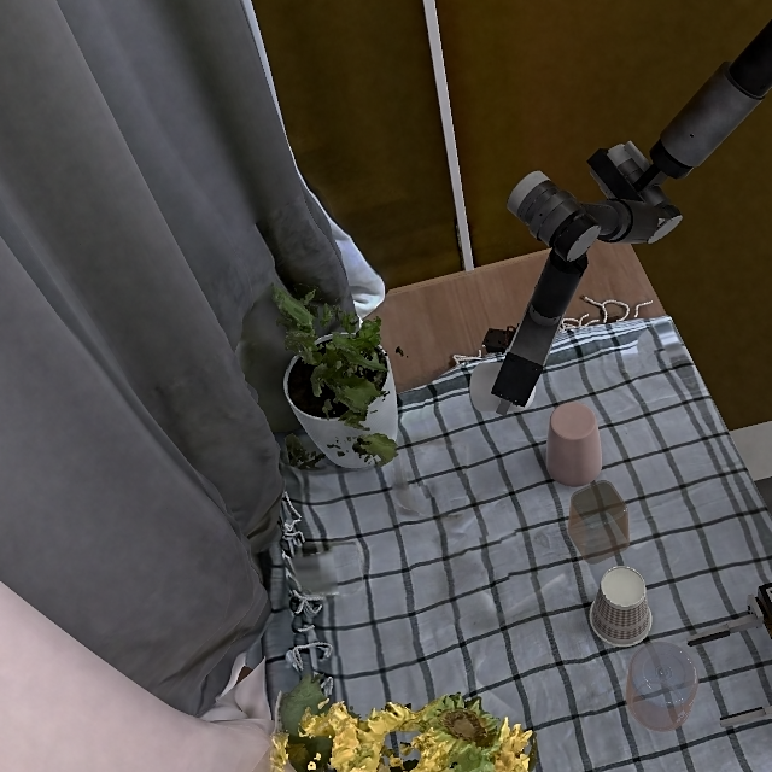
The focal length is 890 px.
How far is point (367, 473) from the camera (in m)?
1.268
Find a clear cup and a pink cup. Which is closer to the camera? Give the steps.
Clear cup: pixel (672, 674), depth ≈ 91.5 cm
Pink cup: pixel (577, 434), depth ≈ 112.0 cm
Depths: 91.5 < 112.0
Closer: clear cup
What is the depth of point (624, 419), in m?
1.246
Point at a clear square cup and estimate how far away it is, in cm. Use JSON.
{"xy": [596, 509], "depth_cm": 107.1}
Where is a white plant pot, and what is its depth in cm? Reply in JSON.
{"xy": [357, 399], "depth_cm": 109.7}
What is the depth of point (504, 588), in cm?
113.2
